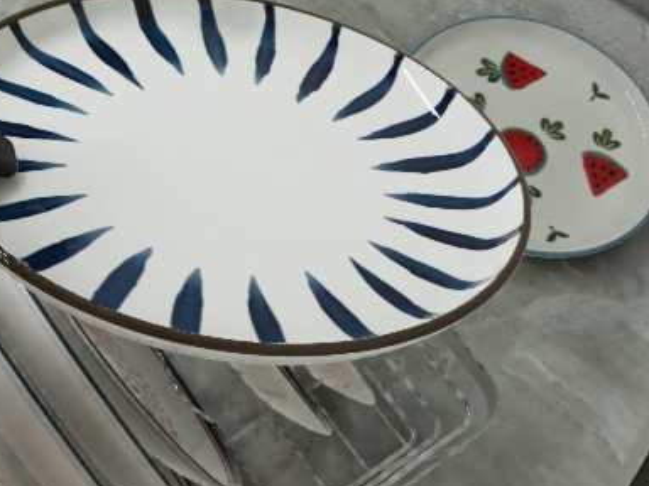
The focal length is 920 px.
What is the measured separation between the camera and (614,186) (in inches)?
27.25

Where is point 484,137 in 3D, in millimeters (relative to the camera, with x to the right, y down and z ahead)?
(59, -39, 356)

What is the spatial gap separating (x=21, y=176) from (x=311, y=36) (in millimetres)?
152

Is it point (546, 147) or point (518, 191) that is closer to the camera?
point (518, 191)

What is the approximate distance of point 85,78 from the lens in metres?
0.342

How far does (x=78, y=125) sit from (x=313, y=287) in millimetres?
105

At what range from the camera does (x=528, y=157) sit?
2.265 feet

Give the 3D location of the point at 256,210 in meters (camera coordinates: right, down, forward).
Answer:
(-0.023, -0.011, 0.306)

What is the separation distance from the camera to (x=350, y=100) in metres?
0.372

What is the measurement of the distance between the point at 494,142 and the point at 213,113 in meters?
0.104

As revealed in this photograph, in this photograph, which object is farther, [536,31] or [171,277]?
[536,31]

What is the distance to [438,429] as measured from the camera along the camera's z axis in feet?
1.733

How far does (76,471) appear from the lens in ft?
1.127

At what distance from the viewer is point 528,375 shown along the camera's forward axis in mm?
618

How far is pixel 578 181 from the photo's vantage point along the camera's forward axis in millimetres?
689

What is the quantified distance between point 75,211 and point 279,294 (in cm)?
7.0

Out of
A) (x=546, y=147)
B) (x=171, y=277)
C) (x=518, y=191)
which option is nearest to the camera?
(x=171, y=277)

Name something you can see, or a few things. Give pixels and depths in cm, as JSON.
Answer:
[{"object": "white patterned plate", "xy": [114, 461], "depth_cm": 37.0}, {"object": "dish rack", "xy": [469, 365], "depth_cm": 49.2}]
